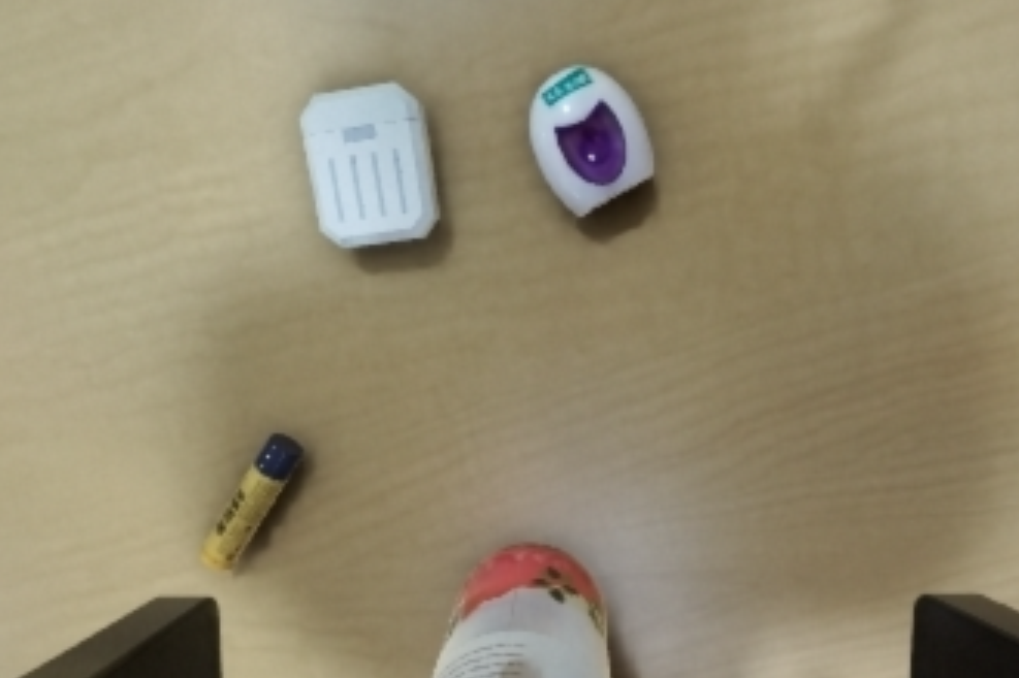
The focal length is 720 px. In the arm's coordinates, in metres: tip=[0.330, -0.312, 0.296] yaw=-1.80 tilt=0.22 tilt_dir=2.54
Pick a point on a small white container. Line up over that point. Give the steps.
Small white container: pixel (611, 147)
Going straight down, the gripper lands at: (565, 374)
Offset right in the picture ≈ 0.015 m
Offset up in the picture ≈ 0.085 m
Picture right, in the arm's axes = (cos(yaw), sin(yaw)) = (cos(-1.80), sin(-1.80)) = (-0.227, -0.974)
Picture up, in the arm's axes = (-sin(yaw), cos(yaw)) = (0.974, -0.227)
Move = offset right × picture right + offset up × picture up = 0.015 × (-0.227, -0.974) + 0.085 × (0.974, -0.227) = (0.079, -0.034) m
Goal = tip + move = (0.330, -0.312) + (0.079, -0.034) = (0.409, -0.346) m
Distance to move = √(0.079² + (-0.034)²) = 0.086 m
Lined up already (within 0.02 m)? 0.086 ≥ 0.02, so no
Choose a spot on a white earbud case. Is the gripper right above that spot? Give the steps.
White earbud case: pixel (388, 156)
Going straight down, the gripper lands at: (565, 374)
Offset right in the picture ≈ -0.064 m
Offset up in the picture ≈ 0.083 m
Picture right, in the arm's axes = (cos(yaw), sin(yaw)) = (cos(-1.80), sin(-1.80)) = (-0.227, -0.974)
Picture up, in the arm's axes = (-sin(yaw), cos(yaw)) = (0.974, -0.227)
Move = offset right × picture right + offset up × picture up = -0.064 × (-0.227, -0.974) + 0.083 × (0.974, -0.227) = (0.095, 0.043) m
Goal = tip + move = (0.330, -0.312) + (0.095, 0.043) = (0.425, -0.269) m
Distance to move = √(0.095² + 0.043²) = 0.104 m
Lined up (within 0.02 m)? 0.104 ≥ 0.02, so no
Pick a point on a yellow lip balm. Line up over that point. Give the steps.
Yellow lip balm: pixel (230, 540)
Going straight down, the gripper lands at: (565, 374)
Offset right in the picture ≈ -0.144 m
Offset up in the picture ≈ -0.073 m
Picture right, in the arm's axes = (cos(yaw), sin(yaw)) = (cos(-1.80), sin(-1.80)) = (-0.227, -0.974)
Picture up, in the arm's axes = (-sin(yaw), cos(yaw)) = (0.974, -0.227)
Move = offset right × picture right + offset up × picture up = -0.144 × (-0.227, -0.974) + (-0.073) × (0.974, -0.227) = (-0.038, 0.157) m
Goal = tip + move = (0.330, -0.312) + (-0.038, 0.157) = (0.292, -0.155) m
Distance to move = √((-0.038)² + 0.157²) = 0.162 m
Lined up already (within 0.02 m)? 0.162 ≥ 0.02, so no
